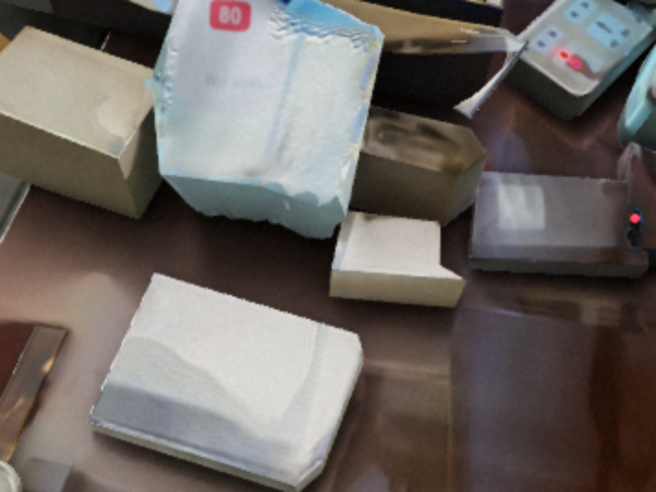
Need depth of the blue wipes pack at x=255, y=135 from the camera. Use a full sentence.
Answer:
The distance from the camera to the blue wipes pack at x=255, y=135 is 22 inches.
Range to the beige carton at x=52, y=117? Use a full sentence.
Answer:
In this image, the depth of the beige carton at x=52, y=117 is roughly 22 inches.
Tell me how far into the scene point x=58, y=6 sits, measured from the camera. Use a full sentence.
Answer:
The distance from the camera to point x=58, y=6 is 27 inches.
More than 30 inches between the camera and point x=2, y=153? Yes or no?
Answer:
No
How much distance separates the camera from point x=513, y=190? Use a full sentence.
Answer:
The range from the camera to point x=513, y=190 is 25 inches.
